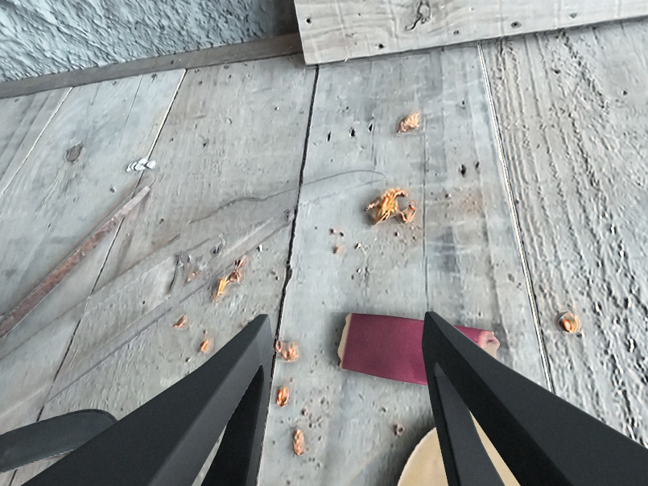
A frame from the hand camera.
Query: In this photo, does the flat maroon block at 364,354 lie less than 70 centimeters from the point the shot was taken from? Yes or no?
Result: Yes.
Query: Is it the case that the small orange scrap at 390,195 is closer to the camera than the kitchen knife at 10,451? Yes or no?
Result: No.
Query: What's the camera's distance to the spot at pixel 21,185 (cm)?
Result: 50.3 centimeters.
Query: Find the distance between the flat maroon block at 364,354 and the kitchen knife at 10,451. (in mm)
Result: 211 millimeters.
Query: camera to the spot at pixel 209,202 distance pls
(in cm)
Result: 40.8 centimeters.
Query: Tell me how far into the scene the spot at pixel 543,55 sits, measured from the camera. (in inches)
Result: 15.9 inches.
